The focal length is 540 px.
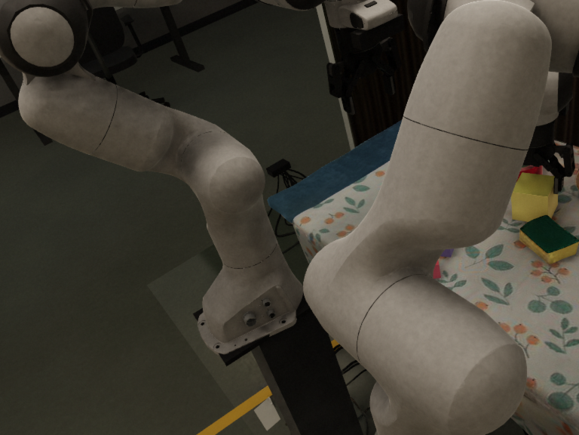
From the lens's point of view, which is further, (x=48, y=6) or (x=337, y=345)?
(x=337, y=345)

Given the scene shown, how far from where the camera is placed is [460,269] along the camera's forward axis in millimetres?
1030

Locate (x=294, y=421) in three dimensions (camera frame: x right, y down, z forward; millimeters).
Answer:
(11, 449, 1196)

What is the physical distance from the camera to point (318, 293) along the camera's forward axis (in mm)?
553

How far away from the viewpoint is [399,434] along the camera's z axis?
548 millimetres

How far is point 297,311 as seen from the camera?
1.052 meters

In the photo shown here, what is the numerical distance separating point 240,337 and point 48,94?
546 mm

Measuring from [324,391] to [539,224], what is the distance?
22.57 inches

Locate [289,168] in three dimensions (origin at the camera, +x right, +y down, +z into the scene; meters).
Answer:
(0.003, -0.271, 2.985)

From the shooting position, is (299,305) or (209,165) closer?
(209,165)

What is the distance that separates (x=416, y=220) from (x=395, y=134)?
3.626 feet

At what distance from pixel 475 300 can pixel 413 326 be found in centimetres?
55.3

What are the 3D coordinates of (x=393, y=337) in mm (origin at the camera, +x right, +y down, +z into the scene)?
(90, 103, 466)

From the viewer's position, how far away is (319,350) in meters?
1.136

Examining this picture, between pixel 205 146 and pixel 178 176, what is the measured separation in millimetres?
97

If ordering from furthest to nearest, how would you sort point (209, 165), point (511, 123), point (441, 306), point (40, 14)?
point (209, 165), point (40, 14), point (441, 306), point (511, 123)

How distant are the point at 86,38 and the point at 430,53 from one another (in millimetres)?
446

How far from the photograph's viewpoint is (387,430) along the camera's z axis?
22.10 inches

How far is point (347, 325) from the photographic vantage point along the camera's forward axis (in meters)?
0.513

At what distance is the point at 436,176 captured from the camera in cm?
43.5

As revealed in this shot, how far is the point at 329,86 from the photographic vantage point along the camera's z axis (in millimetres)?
977

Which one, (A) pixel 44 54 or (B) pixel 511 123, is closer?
(B) pixel 511 123

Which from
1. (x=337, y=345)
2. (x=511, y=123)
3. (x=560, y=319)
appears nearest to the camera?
(x=511, y=123)
